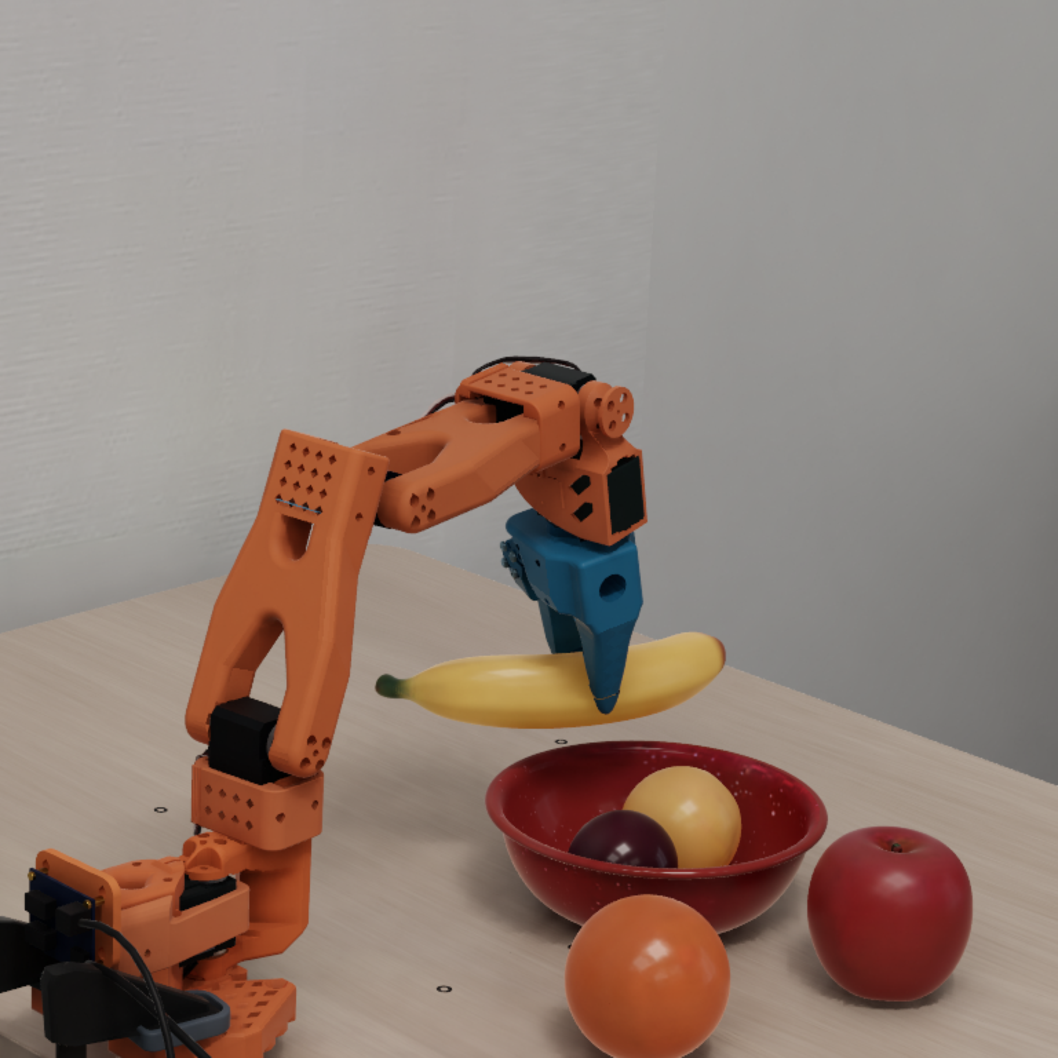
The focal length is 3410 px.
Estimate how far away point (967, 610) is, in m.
2.753
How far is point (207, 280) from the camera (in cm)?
208.0
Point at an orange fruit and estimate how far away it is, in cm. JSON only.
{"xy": [660, 948], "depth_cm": 145.9}
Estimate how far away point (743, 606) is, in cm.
254.1
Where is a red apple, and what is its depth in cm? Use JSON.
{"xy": [880, 907], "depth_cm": 153.0}
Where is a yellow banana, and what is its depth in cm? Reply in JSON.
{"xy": [660, 661], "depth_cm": 167.1}
